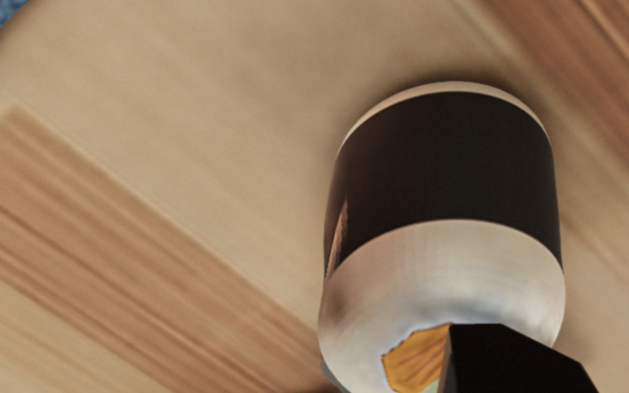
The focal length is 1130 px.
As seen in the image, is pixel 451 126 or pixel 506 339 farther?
pixel 451 126

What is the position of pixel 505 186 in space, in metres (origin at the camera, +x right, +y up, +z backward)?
(0.025, 0.001, -0.147)

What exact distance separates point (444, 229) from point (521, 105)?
28mm

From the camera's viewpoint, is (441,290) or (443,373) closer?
(443,373)

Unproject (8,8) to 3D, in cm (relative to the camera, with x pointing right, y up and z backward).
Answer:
(-3.8, 2.4, -14.1)

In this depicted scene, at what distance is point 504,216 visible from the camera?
5.64 inches

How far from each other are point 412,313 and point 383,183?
0.02m

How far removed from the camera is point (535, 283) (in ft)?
0.46

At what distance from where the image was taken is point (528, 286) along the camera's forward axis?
141 mm

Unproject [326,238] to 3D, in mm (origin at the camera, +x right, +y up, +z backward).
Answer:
(2, -6, -155)

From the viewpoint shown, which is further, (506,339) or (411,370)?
(411,370)

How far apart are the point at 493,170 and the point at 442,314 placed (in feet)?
0.07

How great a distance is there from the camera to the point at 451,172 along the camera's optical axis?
5.75 inches

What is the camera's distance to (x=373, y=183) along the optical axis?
5.86 inches

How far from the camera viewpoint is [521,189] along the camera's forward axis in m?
0.15

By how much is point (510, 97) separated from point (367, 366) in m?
0.04

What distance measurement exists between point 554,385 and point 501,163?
0.187 ft

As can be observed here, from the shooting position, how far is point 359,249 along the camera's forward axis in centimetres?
14.3

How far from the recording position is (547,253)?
145 millimetres

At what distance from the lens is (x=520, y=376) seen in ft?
0.32
